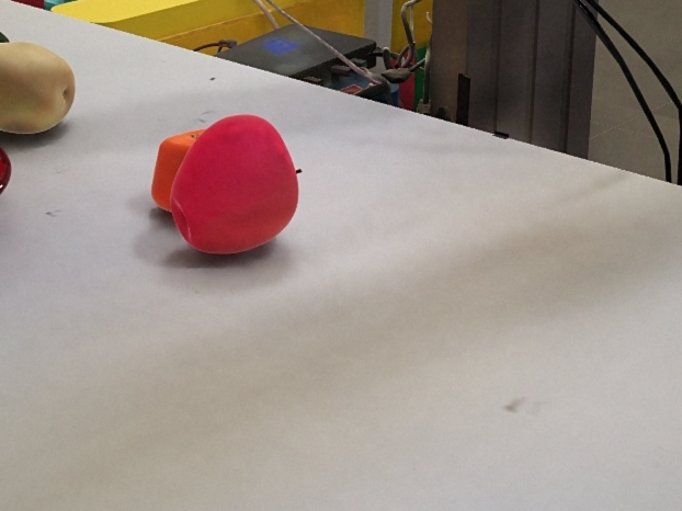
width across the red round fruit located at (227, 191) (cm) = 8.4
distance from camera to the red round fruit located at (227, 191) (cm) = 89.3
